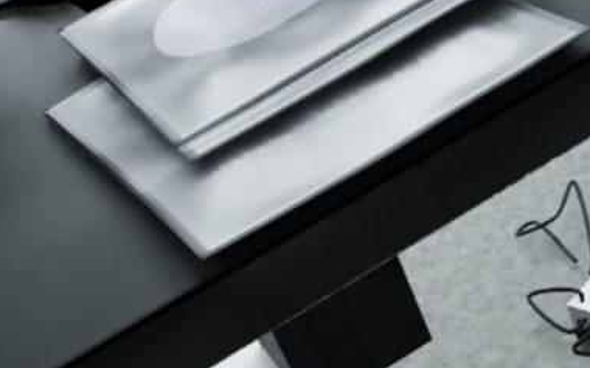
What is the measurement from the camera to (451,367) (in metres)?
1.528

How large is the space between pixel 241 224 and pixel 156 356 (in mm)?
43

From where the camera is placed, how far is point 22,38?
1.775ft

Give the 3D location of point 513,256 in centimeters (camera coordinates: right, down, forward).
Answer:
(29.4, 9.8, 166.2)

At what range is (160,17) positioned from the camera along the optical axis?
1.486ft

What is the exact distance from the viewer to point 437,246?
1.746m

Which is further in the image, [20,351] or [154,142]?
[154,142]

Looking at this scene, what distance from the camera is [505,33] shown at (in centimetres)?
36.4

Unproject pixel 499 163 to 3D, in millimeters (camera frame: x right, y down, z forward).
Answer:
(59, -6, 354)

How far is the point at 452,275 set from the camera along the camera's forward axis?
1677 millimetres

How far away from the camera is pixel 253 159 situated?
351mm

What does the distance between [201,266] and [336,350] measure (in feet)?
2.836

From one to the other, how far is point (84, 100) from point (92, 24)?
50 millimetres

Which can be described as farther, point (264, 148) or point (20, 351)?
point (264, 148)

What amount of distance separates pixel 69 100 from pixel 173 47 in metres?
0.052

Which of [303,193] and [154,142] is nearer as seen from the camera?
[303,193]

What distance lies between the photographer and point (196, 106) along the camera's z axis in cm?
38.2
